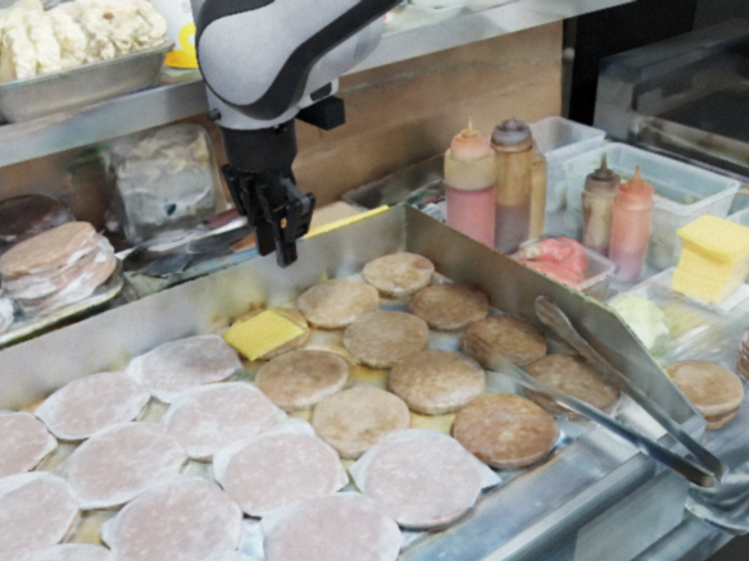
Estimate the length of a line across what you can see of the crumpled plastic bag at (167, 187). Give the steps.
True span: about 15.7 cm
Edge pixels: (151, 134), (184, 243)
Span in pixels = sqrt((184 - 151)^2 + (243 - 134)^2) = 114 px
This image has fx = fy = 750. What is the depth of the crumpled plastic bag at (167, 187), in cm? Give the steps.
Distance from the camera = focal length * true span / span in pixels = 750 * 15.7 / 114 = 103.3 cm
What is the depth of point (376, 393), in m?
0.786
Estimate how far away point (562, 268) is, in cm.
117.3
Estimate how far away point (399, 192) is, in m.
1.357
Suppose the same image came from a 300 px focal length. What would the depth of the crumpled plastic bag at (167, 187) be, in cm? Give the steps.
Distance from the camera = focal length * true span / span in pixels = 300 * 15.7 / 114 = 41.3 cm
